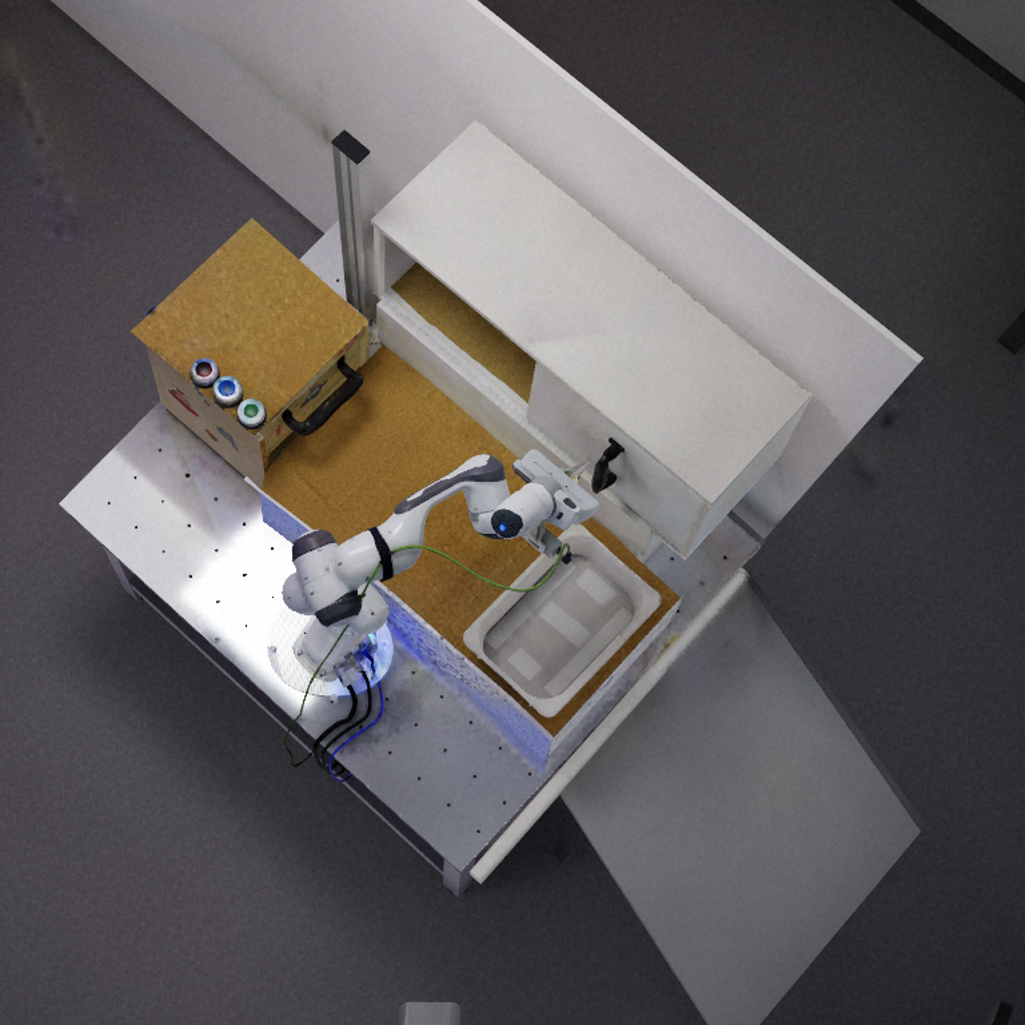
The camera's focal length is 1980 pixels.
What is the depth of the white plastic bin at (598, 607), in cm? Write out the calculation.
True span ~ 41.2 cm
Opposite edges: (504, 679), (619, 559)
Span in pixels = sqrt((619 - 504)**2 + (679 - 559)**2) = 166 px
Distance from the camera = focal length * true span / span in pixels = 1980 * 41.2 / 166 = 491.4 cm
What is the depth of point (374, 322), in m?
4.950
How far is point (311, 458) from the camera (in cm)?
491.3
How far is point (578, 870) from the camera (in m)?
5.607
